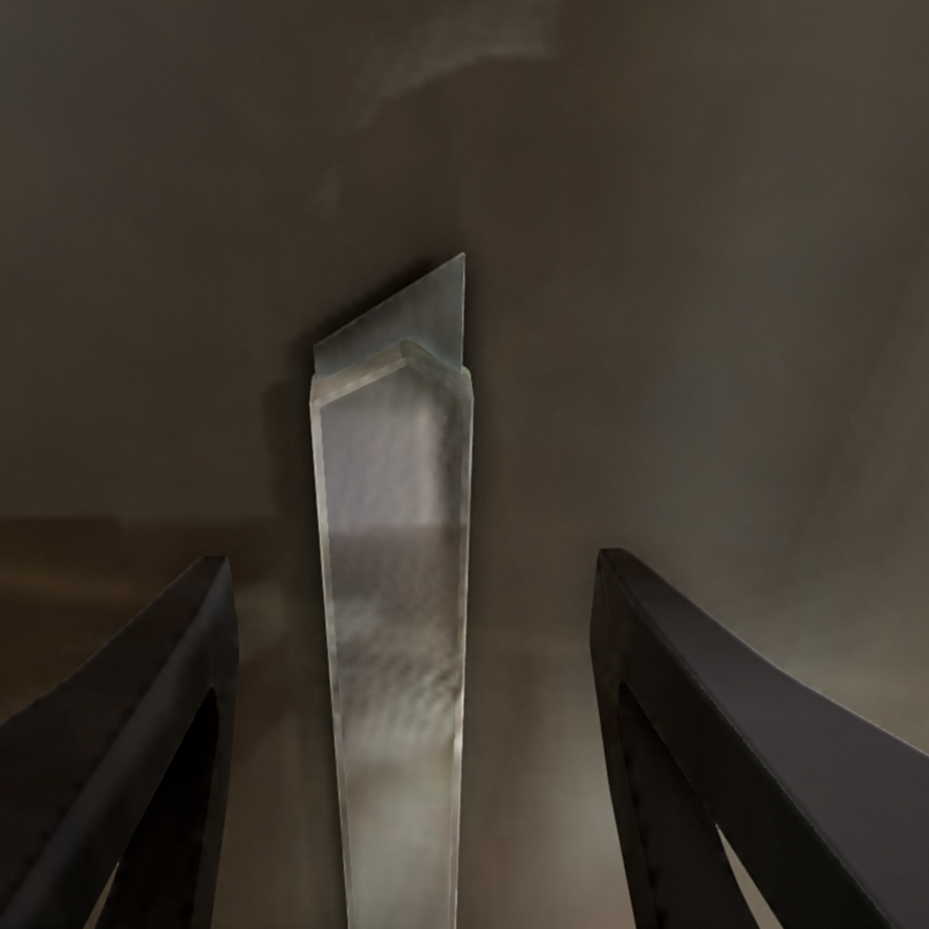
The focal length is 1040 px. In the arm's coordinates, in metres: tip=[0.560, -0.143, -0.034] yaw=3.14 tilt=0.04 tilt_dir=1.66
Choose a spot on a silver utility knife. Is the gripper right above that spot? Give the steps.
Silver utility knife: at (384, 695)
Where the gripper would land: (410, 536)
Gap right in the image ≈ -0.004 m
Gap up in the image ≈ -0.028 m
Image right, in the arm's axes = (cos(yaw), sin(yaw)) = (cos(3.14), sin(3.14)) = (-1.000, 0.002)
Image up, in the arm's axes = (-sin(yaw), cos(yaw)) = (-0.002, -1.000)
Move = gap right × image right + gap up × image up = -0.004 × (-1.000, 0.002) + (-0.028) × (-0.002, -1.000) = (0.004, 0.028) m
Goal = tip + move = (0.560, -0.143) + (0.004, 0.028) = (0.564, -0.115) m
Length of the move = √(0.004² + 0.028²) = 0.028 m
Lined up (within 0.02 m)? 0.028 ≥ 0.02, so no
